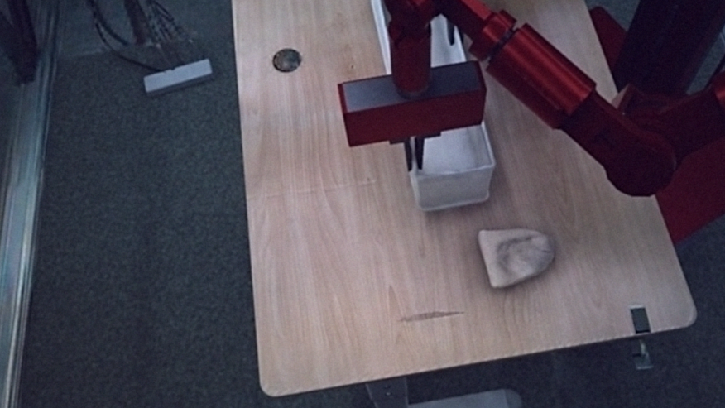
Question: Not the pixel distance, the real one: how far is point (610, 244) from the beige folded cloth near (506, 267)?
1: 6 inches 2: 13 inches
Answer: 1: 6 inches

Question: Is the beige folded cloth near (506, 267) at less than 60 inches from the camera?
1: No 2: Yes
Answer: 2: Yes

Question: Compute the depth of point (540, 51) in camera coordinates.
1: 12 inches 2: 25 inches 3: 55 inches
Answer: 2: 25 inches

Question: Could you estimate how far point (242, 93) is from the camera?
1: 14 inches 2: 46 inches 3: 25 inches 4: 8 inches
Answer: 2: 46 inches

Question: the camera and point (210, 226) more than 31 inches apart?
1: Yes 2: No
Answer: 1: Yes

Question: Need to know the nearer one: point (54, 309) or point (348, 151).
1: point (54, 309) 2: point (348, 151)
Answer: 2: point (348, 151)

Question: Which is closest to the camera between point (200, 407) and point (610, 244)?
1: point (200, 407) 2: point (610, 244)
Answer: 2: point (610, 244)

